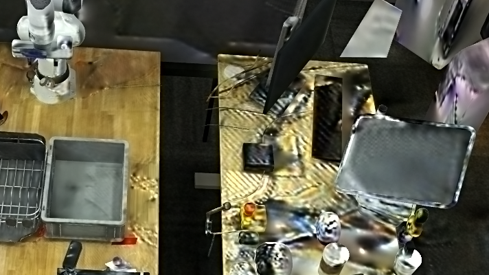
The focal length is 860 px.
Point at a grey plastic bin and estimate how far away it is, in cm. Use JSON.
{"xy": [100, 165], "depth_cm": 335.5}
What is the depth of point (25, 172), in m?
3.263
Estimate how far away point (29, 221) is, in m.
3.014
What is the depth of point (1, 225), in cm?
313.0
